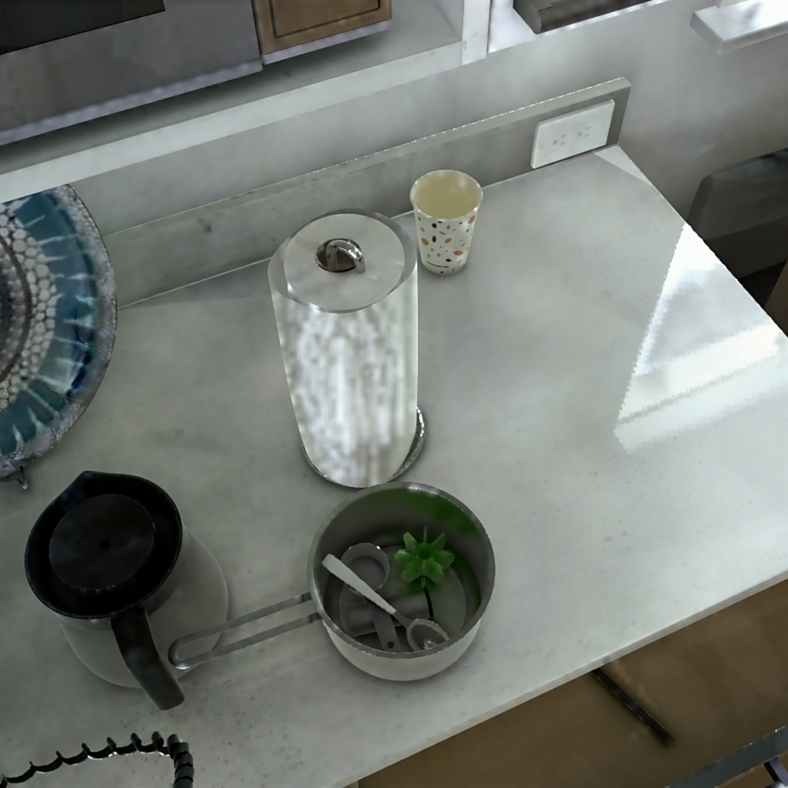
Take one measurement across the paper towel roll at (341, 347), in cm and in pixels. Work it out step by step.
Physical size ≈ 12.9 cm
Endpoints: (281, 349), (417, 346)
Size in the image = √((417 − 281)² + (349 − 346)²) = 136 px
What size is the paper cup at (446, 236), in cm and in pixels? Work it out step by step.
Physical size ≈ 13.1 cm
Endpoints: (446, 170), (446, 274)
Size in the image = 274 − 170 = 104 px
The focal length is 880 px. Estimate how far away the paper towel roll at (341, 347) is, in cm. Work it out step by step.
Depth = focal length × physical size ÷ size in the image = 880 × 12.9 ÷ 136 = 83.5 cm
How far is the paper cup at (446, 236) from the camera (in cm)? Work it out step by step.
Depth = focal length × physical size ÷ size in the image = 880 × 13.1 ÷ 104 = 110.8 cm
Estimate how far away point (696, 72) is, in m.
1.255
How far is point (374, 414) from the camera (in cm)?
85.8
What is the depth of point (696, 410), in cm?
101.0
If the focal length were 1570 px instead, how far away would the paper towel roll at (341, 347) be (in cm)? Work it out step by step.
Depth = focal length × physical size ÷ size in the image = 1570 × 12.9 ÷ 136 = 148.9 cm
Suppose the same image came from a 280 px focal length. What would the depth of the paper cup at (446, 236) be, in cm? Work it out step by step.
Depth = focal length × physical size ÷ size in the image = 280 × 13.1 ÷ 104 = 35.3 cm
